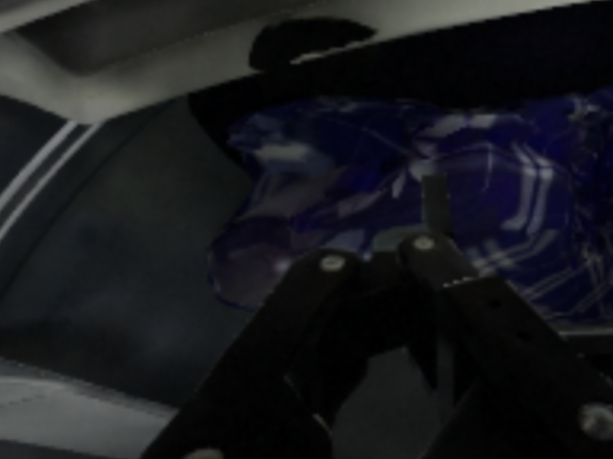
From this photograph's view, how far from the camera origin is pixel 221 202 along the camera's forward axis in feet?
1.902

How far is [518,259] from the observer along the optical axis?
309mm

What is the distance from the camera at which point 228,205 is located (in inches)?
23.11

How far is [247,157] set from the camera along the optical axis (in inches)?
13.03

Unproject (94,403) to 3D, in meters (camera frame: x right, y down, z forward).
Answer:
(-0.126, 0.109, 0.430)

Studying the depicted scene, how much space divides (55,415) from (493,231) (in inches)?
12.55

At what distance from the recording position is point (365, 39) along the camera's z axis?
283mm

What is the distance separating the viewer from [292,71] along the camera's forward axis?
0.309m

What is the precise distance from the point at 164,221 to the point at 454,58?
32.3 cm

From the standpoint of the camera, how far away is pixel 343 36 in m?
0.280

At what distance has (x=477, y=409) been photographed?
8.1 centimetres

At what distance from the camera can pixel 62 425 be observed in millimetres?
464

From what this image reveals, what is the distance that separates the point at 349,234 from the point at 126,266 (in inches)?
11.65

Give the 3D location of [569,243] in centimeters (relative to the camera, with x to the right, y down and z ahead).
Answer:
(15.3, 0.8, 31.0)

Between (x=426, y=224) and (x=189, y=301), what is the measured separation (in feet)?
1.634

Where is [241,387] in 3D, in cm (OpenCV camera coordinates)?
(-0.7, 2.2, 8.9)
